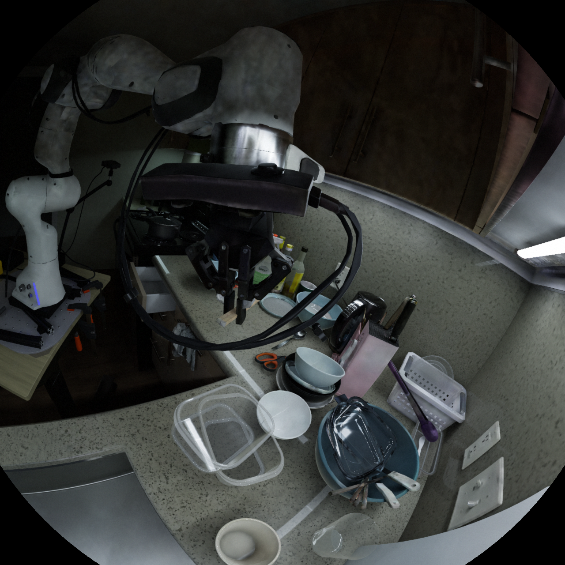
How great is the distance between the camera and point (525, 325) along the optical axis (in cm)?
39.8

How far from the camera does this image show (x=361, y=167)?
618 mm

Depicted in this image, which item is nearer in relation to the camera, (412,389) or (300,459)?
(300,459)

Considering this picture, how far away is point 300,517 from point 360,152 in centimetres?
90.9

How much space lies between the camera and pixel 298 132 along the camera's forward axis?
2.509 ft

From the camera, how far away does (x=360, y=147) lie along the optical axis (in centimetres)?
57.5

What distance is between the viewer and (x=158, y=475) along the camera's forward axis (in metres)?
0.27

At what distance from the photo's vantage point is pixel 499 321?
0.56 metres

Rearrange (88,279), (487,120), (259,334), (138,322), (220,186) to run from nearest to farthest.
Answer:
(220,186), (259,334), (487,120), (88,279), (138,322)

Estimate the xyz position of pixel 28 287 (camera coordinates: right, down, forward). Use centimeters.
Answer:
(-76.3, 1.5, 39.1)

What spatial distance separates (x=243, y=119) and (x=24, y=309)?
0.85m

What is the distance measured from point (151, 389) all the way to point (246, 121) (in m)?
1.58

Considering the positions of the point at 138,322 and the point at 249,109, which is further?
the point at 138,322

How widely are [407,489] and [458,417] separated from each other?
350 mm

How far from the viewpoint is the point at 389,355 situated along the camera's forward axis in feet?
1.79

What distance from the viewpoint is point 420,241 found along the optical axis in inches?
30.25

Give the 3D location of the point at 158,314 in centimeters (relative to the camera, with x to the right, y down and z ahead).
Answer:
(-66.9, 17.5, 111.8)
